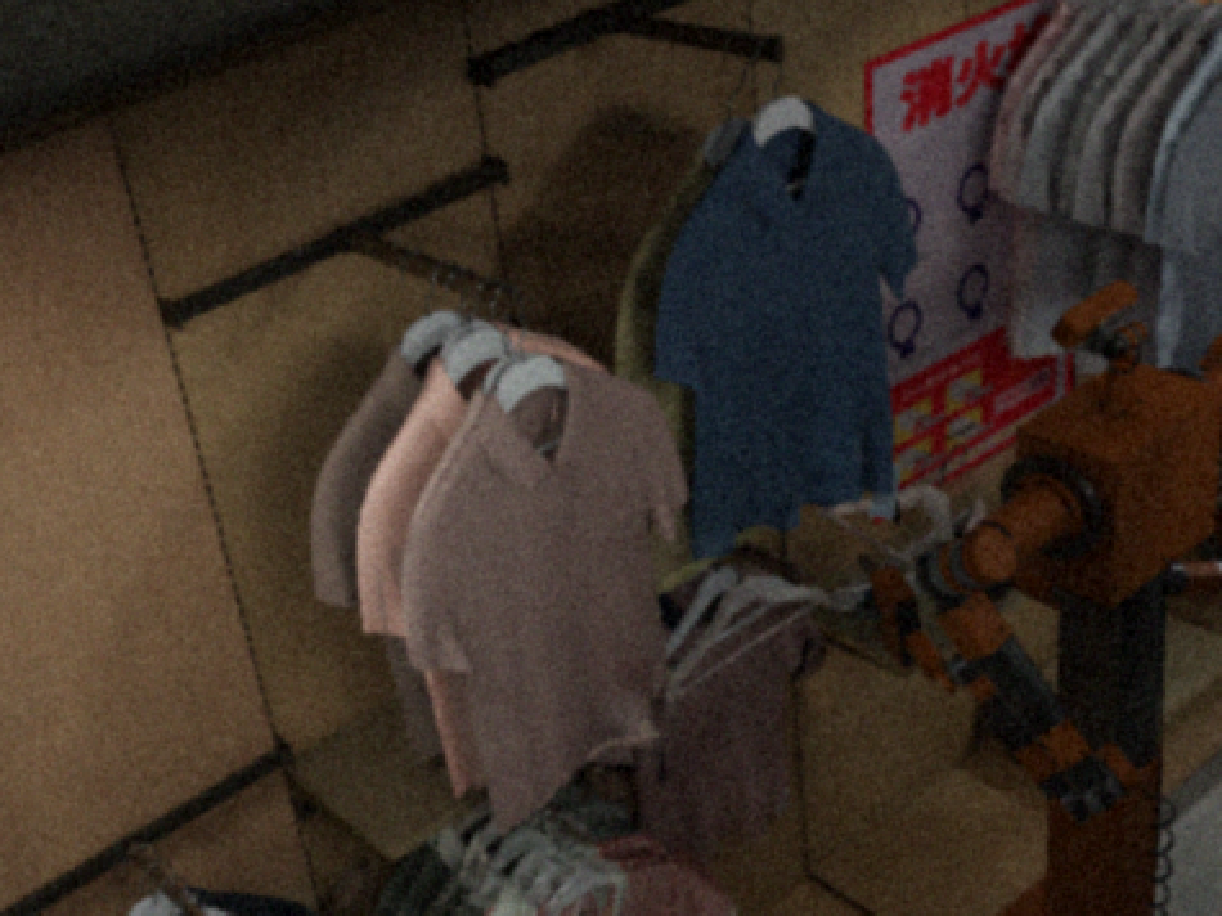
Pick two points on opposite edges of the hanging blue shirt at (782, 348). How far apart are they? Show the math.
Actual size ≈ 68.1 cm
Opposite edges: (770, 526), (800, 100)
Size in pixels = √((800 - 770)² + (526 - 100)²) = 427 px
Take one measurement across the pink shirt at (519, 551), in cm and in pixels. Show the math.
Actual size ≈ 51.8 cm
Opposite edges: (311, 534), (650, 562)
Size in pixels = √((650 - 311)² + (562 - 534)²) = 340 px
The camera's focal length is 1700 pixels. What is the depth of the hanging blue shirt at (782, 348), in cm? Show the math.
Depth = focal length · actual size / size in pixels = 1700 · 68.1 / 427 = 271.1 cm
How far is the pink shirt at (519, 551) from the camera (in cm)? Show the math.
Depth = focal length · actual size / size in pixels = 1700 · 51.8 / 340 = 259.0 cm
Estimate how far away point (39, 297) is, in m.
2.242
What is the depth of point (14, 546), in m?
2.338
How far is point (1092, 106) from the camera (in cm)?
316.1
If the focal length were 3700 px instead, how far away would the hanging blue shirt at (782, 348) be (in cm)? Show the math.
Depth = focal length · actual size / size in pixels = 3700 · 68.1 / 427 = 590.1 cm
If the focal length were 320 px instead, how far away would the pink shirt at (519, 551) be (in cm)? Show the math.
Depth = focal length · actual size / size in pixels = 320 · 51.8 / 340 = 48.8 cm
